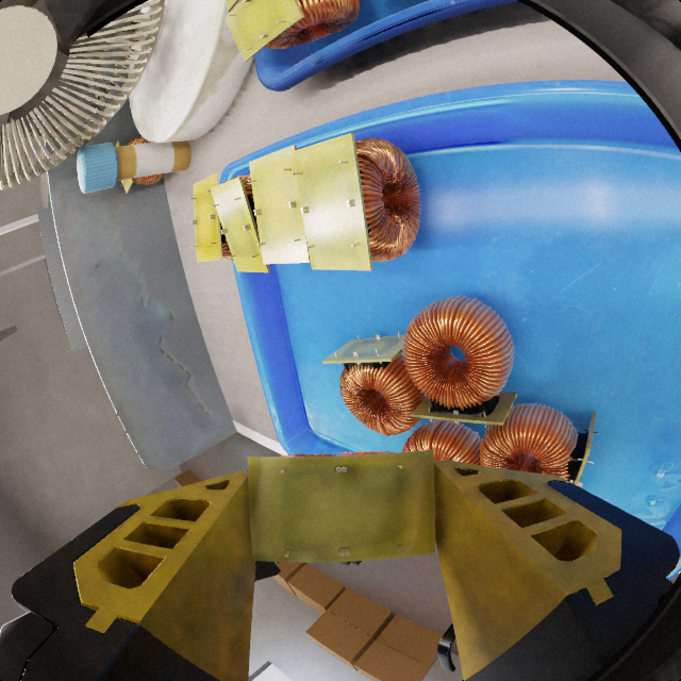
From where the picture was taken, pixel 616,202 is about 0.09 m away.
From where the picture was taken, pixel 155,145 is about 0.23 m away.
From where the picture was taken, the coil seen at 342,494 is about 0.08 m away.
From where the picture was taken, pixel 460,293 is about 0.16 m away.
